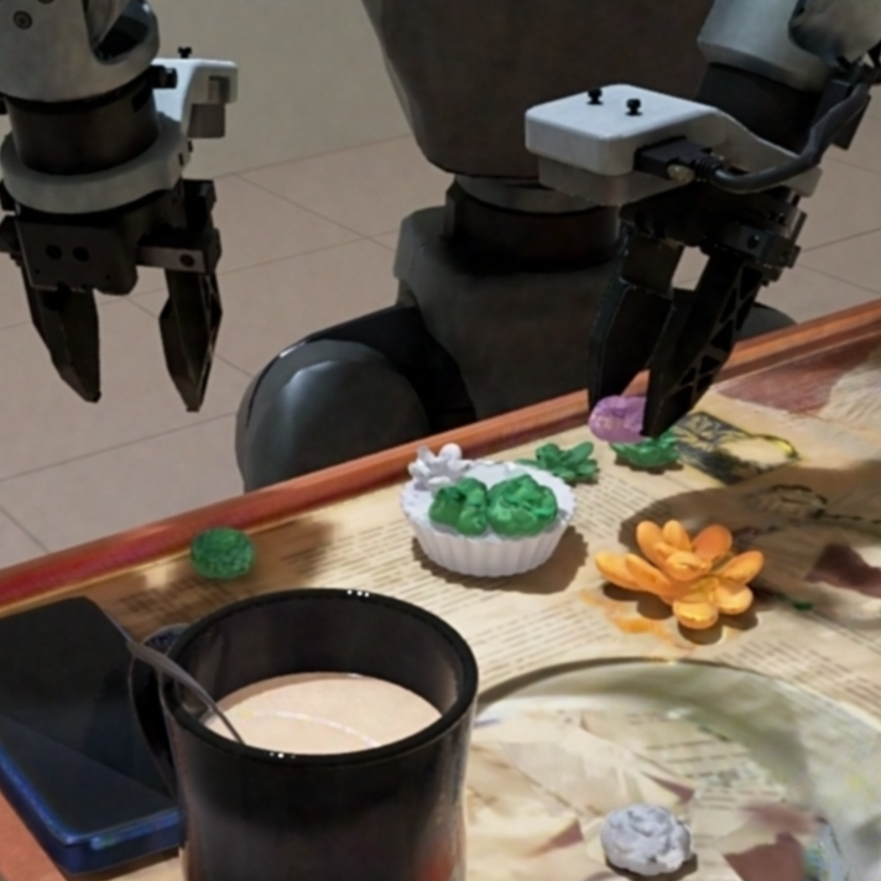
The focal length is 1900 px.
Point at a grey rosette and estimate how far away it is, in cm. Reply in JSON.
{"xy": [662, 834], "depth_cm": 56.1}
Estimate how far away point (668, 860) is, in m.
0.559
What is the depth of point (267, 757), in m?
0.468
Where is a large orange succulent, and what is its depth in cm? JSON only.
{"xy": [715, 568], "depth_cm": 70.7}
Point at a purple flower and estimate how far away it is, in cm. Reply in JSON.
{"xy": [618, 421], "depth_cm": 72.5}
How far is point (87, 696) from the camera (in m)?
0.639
